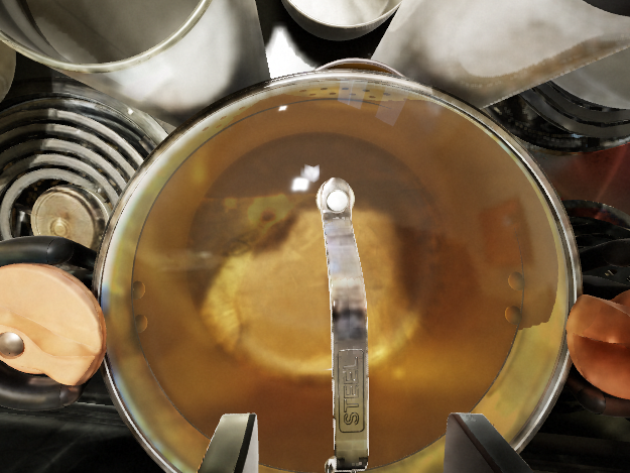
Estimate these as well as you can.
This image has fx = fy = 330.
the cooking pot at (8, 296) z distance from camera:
13.0 cm
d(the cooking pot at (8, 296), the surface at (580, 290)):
25.1 cm
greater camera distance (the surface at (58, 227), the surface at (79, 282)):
the surface at (58, 227)
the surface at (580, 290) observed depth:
15.5 cm
